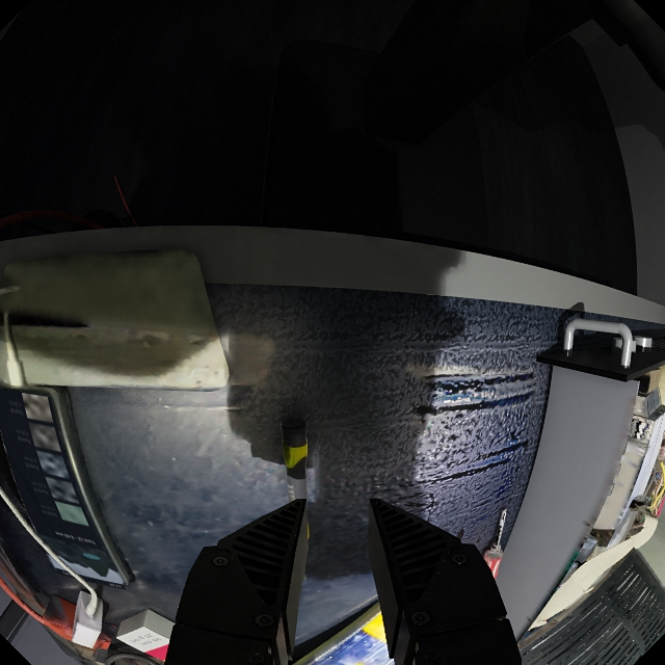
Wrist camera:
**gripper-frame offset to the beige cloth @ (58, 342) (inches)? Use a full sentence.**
In the tool frame, the beige cloth @ (58, 342) is offset from the fingertips by 6.2 inches to the left, 3.1 inches up and 0.3 inches forward.

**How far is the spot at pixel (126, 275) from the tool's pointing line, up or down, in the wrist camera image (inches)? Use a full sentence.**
For the arm to point straight at the spot at pixel (126, 275), its up/down shift in the gripper's own frame is 4.5 inches up.

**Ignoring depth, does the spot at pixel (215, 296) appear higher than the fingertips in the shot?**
Yes.

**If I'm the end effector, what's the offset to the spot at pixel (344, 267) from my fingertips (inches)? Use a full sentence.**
I can touch the spot at pixel (344, 267) with my fingertips by moving 0.2 inches to the right, 4.9 inches up and 2.1 inches forward.

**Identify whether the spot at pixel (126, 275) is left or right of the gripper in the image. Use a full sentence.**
To line up with the spot at pixel (126, 275), the gripper must shift left.

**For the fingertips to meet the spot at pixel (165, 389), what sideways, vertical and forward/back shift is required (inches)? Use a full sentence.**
In the tool frame, the spot at pixel (165, 389) is offset from the fingertips by 3.8 inches to the left, 2.1 inches up and 1.4 inches forward.

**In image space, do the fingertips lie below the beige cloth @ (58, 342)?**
Yes.

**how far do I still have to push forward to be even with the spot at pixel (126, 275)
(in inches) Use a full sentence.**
Along the tool axis, the spot at pixel (126, 275) sits beyond the tool tip by 0.7 inches.

